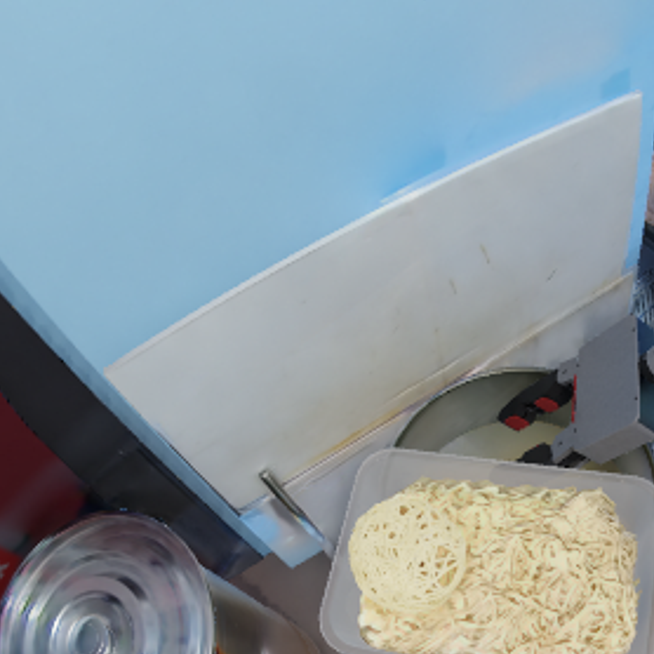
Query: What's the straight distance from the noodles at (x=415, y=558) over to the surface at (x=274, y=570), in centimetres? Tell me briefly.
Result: ~66.8 cm
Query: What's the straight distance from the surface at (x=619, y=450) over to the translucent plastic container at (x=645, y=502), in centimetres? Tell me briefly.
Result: ~7.4 cm
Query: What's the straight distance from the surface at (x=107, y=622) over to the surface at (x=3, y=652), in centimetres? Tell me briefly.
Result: ~16.8 cm
